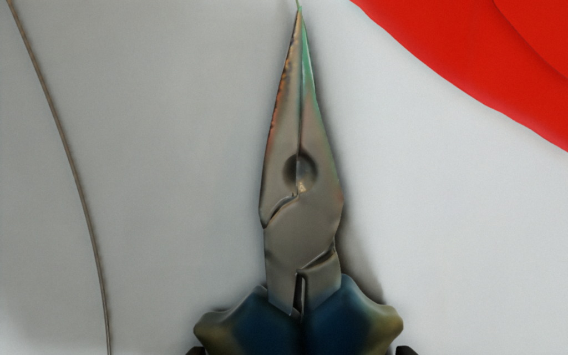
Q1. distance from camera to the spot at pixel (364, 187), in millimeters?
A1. About 107 millimeters

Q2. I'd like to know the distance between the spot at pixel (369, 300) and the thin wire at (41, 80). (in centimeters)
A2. About 9.9 centimeters

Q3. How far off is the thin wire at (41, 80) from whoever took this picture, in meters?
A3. About 0.104 meters

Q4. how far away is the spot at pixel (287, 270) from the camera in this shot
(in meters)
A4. About 0.096 meters

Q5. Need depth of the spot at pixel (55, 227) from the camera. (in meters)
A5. About 0.109 meters

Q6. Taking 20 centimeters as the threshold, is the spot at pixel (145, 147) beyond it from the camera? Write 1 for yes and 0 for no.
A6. 0

